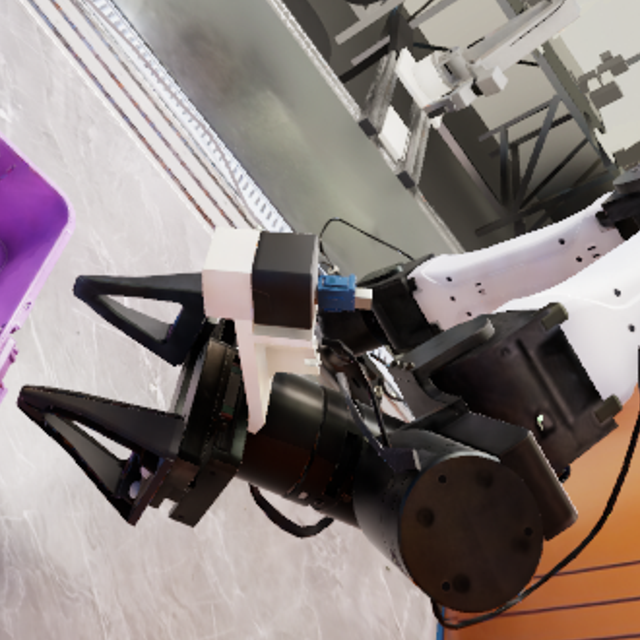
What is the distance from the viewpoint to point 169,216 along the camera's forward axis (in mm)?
662

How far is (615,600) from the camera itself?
0.802m

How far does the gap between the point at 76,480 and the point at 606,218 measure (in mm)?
419

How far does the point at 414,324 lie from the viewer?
28.18 inches

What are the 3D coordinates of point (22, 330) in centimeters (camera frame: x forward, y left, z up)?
(47.4, 20.7, -0.7)

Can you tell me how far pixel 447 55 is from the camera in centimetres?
136.3

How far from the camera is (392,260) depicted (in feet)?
3.416

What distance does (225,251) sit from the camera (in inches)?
11.63

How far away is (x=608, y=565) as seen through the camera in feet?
2.732

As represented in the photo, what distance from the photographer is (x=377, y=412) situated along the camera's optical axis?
32.8 cm

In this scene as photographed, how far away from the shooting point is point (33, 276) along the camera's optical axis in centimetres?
41.5

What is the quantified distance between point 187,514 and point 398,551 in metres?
0.106

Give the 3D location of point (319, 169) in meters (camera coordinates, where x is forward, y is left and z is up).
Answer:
(0.959, 0.006, 0.205)

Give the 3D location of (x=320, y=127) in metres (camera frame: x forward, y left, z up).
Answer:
(1.013, 0.003, 0.279)

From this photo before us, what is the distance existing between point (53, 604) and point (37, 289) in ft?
0.611
